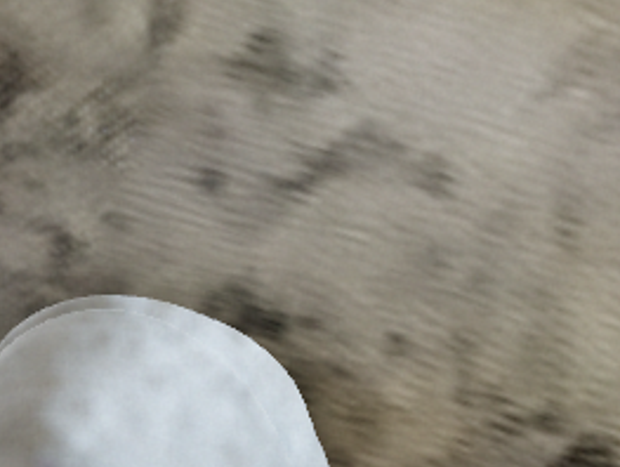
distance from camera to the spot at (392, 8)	0.110 m
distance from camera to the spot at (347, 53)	0.111 m
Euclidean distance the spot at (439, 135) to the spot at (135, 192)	0.032 m
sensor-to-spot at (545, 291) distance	0.117 m
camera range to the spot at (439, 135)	0.113 m
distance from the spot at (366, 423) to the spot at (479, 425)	0.012 m
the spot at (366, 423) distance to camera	0.119 m
